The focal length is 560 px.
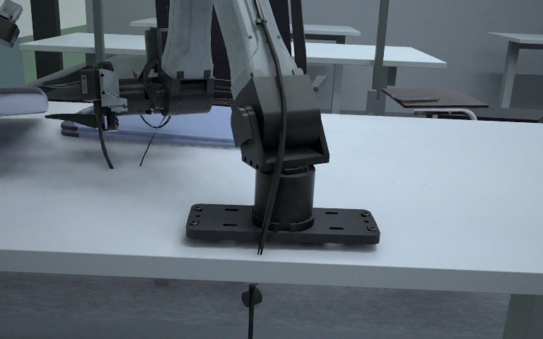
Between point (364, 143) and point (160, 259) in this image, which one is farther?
point (364, 143)

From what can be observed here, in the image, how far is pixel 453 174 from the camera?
826mm

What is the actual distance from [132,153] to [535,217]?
1.864 ft

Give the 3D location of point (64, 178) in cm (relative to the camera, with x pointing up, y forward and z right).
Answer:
(-1.2, 73.8, -27.4)

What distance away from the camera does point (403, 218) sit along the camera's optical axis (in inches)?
25.91

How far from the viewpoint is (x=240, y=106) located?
22.05 inches

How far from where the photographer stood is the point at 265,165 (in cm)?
54.1

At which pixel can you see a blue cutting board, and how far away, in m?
(199,143), 0.903 m

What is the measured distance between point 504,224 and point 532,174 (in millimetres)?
227

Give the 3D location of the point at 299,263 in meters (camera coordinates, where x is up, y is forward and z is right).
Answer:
(-0.091, 0.544, 0.027)

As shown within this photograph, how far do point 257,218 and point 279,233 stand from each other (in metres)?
0.028

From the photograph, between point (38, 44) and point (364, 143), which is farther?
point (38, 44)

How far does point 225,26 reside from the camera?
1.982 ft

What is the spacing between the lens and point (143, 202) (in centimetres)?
67.1

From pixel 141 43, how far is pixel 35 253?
205.6cm

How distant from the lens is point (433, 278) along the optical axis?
547mm

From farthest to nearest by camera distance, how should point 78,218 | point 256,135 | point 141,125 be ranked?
point 141,125 → point 78,218 → point 256,135

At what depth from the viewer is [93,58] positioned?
248.6cm
